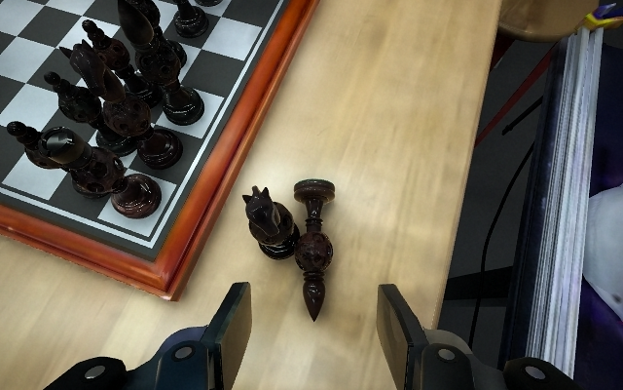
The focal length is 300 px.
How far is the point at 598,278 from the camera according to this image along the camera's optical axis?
288 mm

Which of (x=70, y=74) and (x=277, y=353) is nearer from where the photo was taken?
(x=277, y=353)

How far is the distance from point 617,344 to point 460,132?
251mm

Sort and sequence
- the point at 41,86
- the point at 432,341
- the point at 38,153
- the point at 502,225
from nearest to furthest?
the point at 432,341, the point at 38,153, the point at 41,86, the point at 502,225

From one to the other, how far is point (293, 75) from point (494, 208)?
1277mm

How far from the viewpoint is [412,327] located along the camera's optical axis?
92 millimetres

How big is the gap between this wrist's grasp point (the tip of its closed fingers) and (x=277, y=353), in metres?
0.095

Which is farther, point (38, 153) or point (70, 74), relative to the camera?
point (70, 74)

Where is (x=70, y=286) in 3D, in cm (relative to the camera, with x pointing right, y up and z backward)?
(-16.8, -6.3, -21.1)

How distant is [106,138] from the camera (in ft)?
0.699

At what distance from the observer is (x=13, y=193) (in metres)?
0.214

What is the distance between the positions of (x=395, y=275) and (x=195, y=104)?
7.56 inches

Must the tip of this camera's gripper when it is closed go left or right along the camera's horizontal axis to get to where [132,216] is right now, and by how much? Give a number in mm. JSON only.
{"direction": "left", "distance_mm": 120}

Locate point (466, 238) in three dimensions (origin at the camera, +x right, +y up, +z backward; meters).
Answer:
(0.626, -0.175, -1.225)

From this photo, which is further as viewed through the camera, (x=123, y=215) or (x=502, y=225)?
(x=502, y=225)

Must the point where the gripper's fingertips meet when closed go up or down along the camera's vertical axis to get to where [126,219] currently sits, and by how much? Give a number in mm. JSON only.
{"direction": "up", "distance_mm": 27}

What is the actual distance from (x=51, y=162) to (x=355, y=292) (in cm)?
20.1

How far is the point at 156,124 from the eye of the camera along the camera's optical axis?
0.766ft

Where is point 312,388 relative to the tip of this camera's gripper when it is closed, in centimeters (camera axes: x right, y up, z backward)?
(0.0, -7.7, -6.4)

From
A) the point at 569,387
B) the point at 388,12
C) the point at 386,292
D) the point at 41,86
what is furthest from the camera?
the point at 388,12

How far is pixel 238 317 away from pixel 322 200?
11.9cm

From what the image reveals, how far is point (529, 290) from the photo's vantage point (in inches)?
11.82

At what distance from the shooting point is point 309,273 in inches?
7.71

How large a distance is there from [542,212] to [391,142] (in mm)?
207

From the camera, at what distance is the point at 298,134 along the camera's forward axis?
254 millimetres

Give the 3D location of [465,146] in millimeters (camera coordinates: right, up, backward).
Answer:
(127, 40, -250)

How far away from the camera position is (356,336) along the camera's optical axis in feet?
0.658
